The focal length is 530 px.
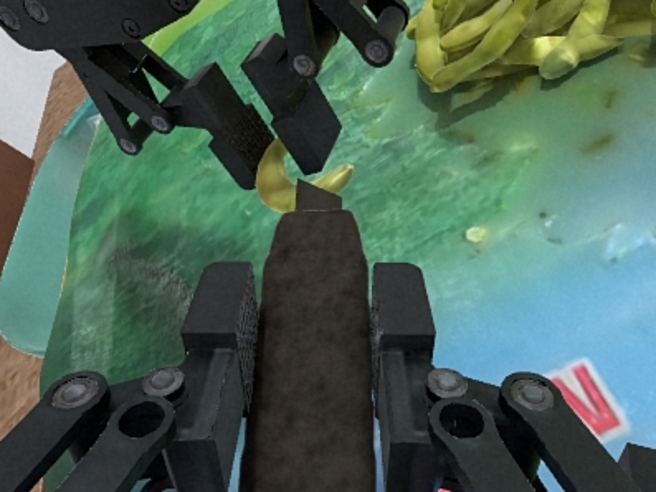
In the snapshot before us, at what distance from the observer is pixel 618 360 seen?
0.462 ft

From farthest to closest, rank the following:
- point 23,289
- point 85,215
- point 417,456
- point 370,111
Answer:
point 23,289
point 85,215
point 370,111
point 417,456

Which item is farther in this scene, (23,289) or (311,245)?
(23,289)

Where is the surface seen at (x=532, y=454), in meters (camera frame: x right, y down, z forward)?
(0.026, 0.026, 0.064)

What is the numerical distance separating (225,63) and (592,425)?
28.3cm

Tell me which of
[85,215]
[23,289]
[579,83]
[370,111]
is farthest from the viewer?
[23,289]

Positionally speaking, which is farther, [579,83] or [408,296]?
[579,83]

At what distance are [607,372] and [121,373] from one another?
0.21 metres

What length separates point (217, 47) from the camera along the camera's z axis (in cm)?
34.2

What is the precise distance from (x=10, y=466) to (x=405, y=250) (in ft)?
0.51

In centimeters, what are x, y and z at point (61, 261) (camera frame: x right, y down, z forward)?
(-31.5, 1.9, 63.1)

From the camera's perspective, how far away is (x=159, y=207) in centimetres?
29.9

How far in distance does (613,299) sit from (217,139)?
0.12 m

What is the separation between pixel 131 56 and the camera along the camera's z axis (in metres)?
0.15

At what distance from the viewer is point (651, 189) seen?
0.16 m

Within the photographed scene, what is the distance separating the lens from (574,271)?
0.16 metres

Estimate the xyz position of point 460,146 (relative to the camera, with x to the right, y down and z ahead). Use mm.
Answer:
(52, -39, 206)

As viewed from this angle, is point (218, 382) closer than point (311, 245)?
Yes

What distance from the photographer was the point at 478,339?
0.541ft

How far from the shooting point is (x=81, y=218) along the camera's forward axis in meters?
0.35

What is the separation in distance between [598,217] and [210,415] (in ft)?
0.47

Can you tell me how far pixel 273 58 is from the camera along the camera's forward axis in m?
0.13

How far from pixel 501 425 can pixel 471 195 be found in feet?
0.46
